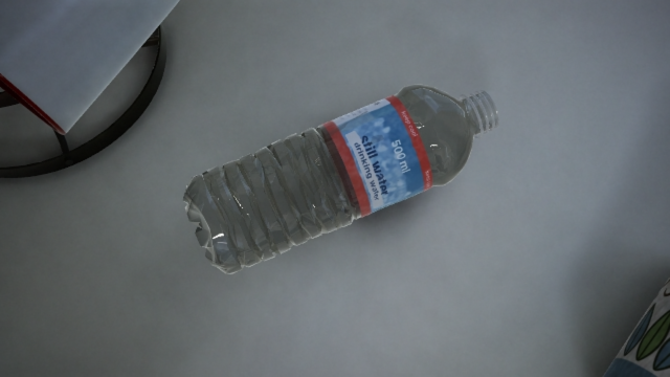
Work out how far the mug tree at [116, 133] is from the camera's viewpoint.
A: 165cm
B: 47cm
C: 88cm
B
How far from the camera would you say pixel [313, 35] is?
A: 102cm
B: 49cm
B
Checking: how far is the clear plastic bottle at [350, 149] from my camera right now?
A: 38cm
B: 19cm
A
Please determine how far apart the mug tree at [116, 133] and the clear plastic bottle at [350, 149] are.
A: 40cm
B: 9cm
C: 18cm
C
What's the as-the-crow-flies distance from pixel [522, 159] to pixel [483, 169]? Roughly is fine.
3cm
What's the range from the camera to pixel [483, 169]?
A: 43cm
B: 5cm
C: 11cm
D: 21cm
A
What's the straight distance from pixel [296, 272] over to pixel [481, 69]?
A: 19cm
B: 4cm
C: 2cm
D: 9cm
A
